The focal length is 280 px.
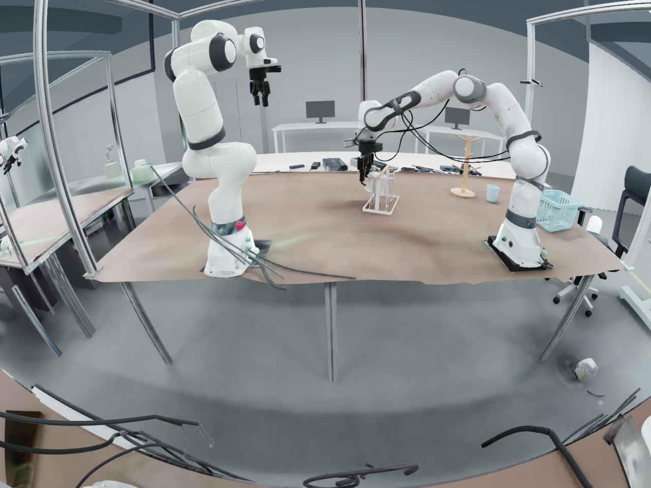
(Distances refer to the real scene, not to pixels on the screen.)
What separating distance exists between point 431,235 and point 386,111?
0.51 meters

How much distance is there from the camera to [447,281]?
0.79 m

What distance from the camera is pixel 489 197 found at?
1338mm

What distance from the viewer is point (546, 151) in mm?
722

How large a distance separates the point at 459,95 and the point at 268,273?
87.0cm

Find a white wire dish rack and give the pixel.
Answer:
[378,184]

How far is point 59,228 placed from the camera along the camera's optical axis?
4.246ft

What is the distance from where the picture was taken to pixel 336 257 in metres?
0.93

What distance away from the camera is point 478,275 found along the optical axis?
81.0 centimetres

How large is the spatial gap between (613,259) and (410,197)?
111.2 cm

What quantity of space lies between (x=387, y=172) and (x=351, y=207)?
0.863 feet

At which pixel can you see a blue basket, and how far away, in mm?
[552,216], 1005 mm

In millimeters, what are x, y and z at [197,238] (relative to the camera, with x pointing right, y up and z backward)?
(-534, 22, -1086)

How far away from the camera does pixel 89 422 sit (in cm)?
17.1

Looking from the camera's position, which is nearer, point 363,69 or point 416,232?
point 416,232

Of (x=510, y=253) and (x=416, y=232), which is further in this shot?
(x=416, y=232)

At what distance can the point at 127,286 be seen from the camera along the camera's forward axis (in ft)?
3.46

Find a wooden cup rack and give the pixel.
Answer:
(468,195)

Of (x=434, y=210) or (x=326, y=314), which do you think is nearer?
(x=326, y=314)

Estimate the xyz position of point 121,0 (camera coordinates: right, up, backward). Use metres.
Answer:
(-0.985, 1.179, -0.726)
